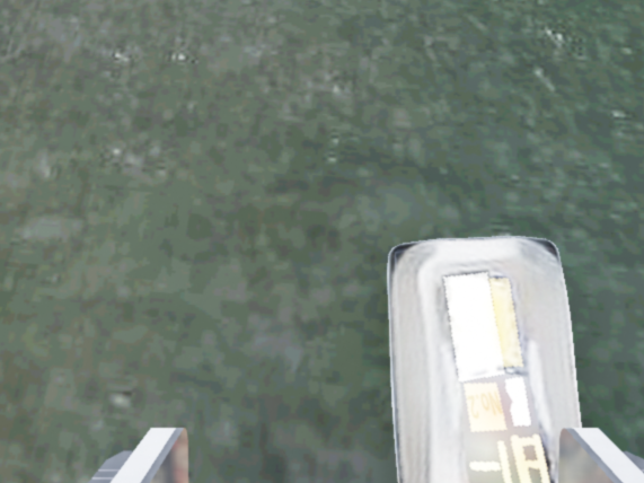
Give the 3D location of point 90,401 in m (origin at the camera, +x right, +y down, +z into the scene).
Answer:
(-0.071, 0.049, 0.255)

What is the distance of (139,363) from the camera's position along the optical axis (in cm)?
25.8

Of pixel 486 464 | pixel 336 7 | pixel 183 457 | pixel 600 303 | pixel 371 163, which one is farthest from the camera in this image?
pixel 336 7

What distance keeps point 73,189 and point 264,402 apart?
9.7 cm

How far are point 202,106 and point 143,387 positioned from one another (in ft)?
0.321

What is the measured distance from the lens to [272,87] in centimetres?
28.9

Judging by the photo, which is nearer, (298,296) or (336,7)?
(298,296)

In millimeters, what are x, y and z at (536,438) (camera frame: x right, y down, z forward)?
(56, 51, 214)

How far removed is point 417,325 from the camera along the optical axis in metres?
0.228

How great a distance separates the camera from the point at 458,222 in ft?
0.881

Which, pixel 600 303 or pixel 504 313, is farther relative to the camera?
pixel 600 303

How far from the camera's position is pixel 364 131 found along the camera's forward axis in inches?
11.07

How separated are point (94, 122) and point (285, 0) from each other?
3.21 inches

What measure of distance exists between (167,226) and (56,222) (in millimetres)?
37

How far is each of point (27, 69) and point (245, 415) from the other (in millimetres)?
147

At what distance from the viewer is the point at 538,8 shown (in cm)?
29.4

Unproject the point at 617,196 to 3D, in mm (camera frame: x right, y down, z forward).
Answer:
(97, -15, 269)

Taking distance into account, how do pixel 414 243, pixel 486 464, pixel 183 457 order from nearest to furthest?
pixel 183 457 < pixel 486 464 < pixel 414 243

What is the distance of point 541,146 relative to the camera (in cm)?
27.6

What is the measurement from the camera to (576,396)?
22.2 cm

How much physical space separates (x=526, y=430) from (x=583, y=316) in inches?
2.21

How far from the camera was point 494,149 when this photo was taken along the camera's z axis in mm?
277

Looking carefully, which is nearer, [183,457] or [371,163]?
[183,457]
